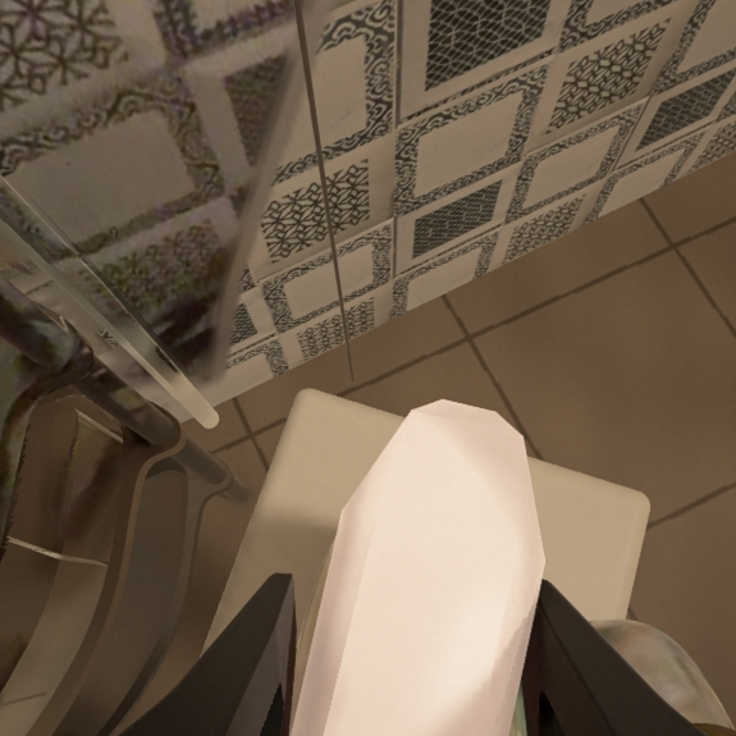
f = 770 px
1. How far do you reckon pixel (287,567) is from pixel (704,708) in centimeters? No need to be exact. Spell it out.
twenty-three centimetres
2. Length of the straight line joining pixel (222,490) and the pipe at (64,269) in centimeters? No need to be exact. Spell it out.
thirty-five centimetres
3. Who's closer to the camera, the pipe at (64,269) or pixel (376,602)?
pixel (376,602)
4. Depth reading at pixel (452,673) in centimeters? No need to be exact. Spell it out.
nine centimetres
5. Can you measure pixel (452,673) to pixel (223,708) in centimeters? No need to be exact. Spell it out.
three centimetres
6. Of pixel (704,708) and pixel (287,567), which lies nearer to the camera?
pixel (704,708)
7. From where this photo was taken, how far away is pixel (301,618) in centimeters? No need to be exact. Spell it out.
thirty-eight centimetres
